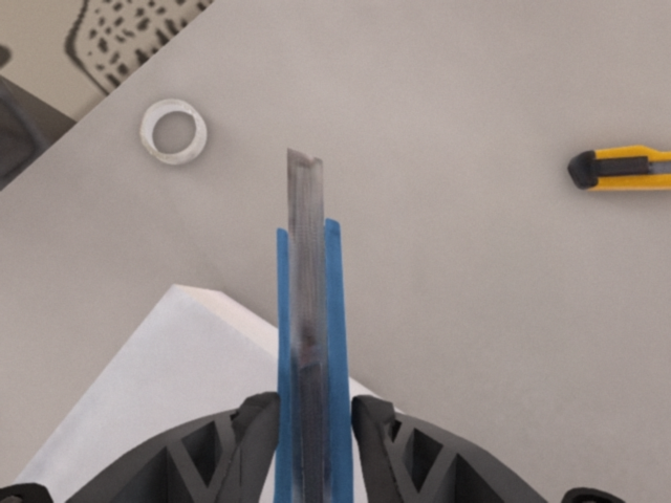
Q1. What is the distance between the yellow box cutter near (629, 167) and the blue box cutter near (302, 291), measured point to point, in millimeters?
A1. about 283 mm

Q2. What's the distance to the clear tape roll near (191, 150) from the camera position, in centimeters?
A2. about 29.6 cm

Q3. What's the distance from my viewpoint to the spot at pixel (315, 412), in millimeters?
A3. about 102 mm

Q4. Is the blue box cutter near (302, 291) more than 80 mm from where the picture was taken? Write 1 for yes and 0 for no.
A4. 1

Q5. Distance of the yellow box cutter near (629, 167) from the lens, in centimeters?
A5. about 28.5 cm

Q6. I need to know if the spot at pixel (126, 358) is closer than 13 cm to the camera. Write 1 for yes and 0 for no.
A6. 0

